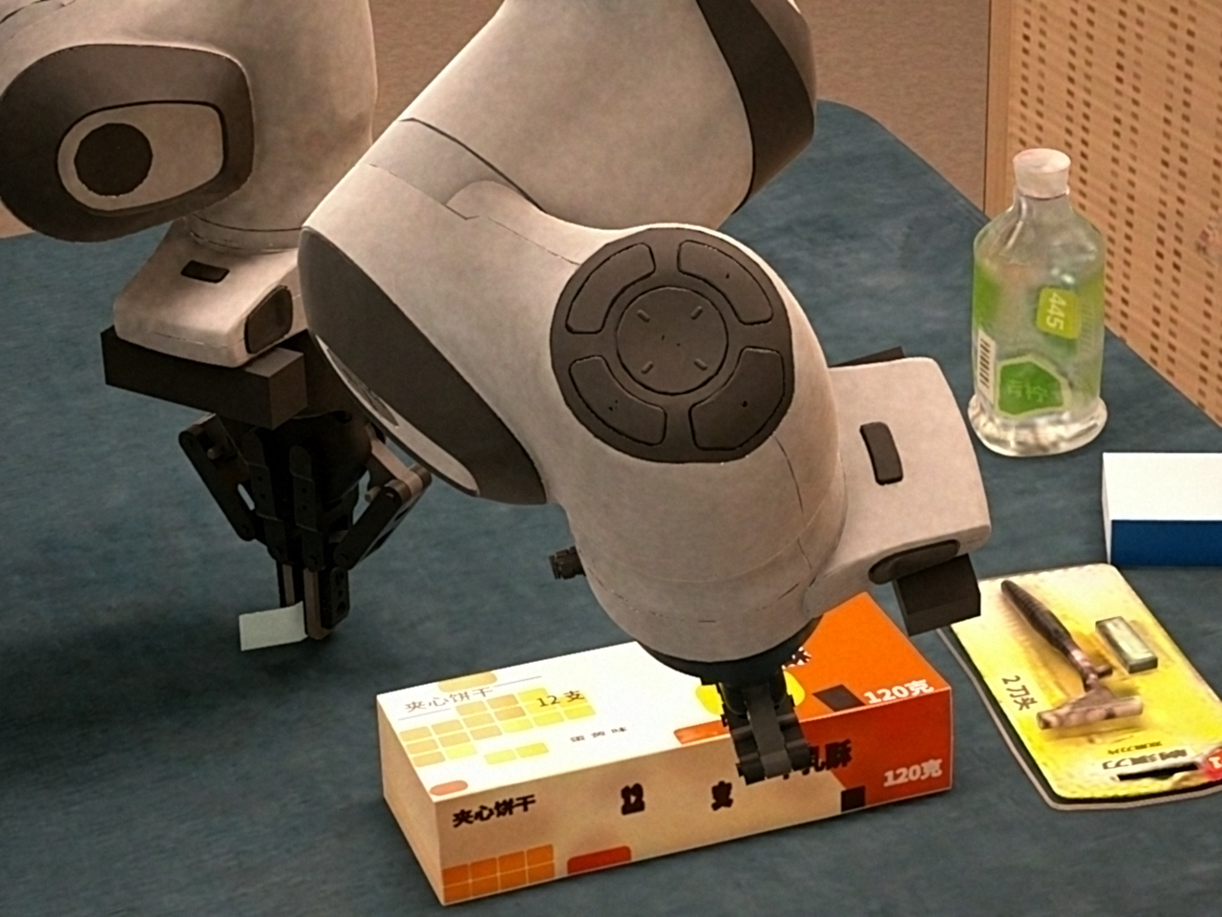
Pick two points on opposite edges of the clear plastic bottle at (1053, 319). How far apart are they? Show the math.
Real size ≈ 6.5 cm
Edges: (971, 319), (1104, 319)
Size in pixels = 1104 − 971 = 133 px
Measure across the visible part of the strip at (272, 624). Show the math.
Real size ≈ 3.0 cm
Edges: (240, 630), (303, 620)
Size in pixels = √((303 − 240)² + (630 − 620)²) = 64 px
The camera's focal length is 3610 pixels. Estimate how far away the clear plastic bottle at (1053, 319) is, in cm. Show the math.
Depth = focal length × real size ÷ size in pixels = 3610 × 6.5 ÷ 133 = 176.4 cm
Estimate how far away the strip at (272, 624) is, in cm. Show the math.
Depth = focal length × real size ÷ size in pixels = 3610 × 3.0 ÷ 64 = 169.2 cm
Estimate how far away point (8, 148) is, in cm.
146.9
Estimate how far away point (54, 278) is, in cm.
203.5
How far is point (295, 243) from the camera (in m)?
1.537
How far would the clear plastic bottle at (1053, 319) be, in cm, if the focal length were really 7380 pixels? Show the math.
Depth = focal length × real size ÷ size in pixels = 7380 × 6.5 ÷ 133 = 360.7 cm
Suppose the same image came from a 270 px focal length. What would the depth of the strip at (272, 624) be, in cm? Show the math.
Depth = focal length × real size ÷ size in pixels = 270 × 3.0 ÷ 64 = 12.7 cm
